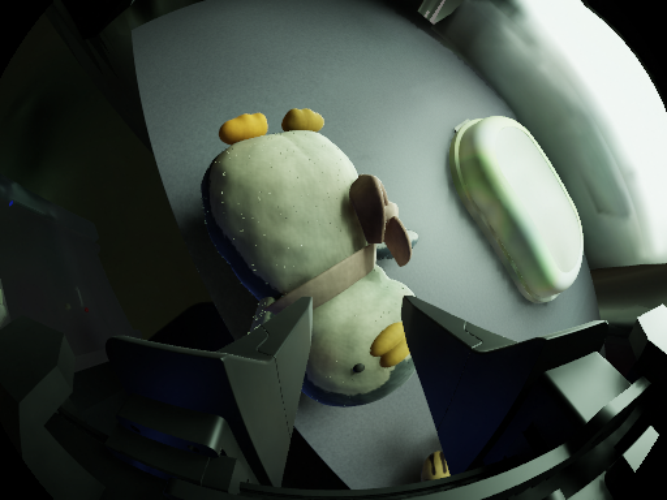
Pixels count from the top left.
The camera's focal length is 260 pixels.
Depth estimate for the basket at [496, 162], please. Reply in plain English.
It's roughly 0.258 metres from the lens.

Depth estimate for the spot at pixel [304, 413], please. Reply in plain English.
It's roughly 0.216 metres from the lens.

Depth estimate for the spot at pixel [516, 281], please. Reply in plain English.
It's roughly 0.290 metres from the lens.

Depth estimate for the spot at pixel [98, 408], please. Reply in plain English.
It's roughly 0.293 metres from the lens.

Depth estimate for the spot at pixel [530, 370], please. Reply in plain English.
It's roughly 0.035 metres from the lens.

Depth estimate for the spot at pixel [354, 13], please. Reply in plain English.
It's roughly 0.343 metres from the lens.

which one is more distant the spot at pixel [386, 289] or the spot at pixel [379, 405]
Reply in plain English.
The spot at pixel [379, 405] is the farther one.

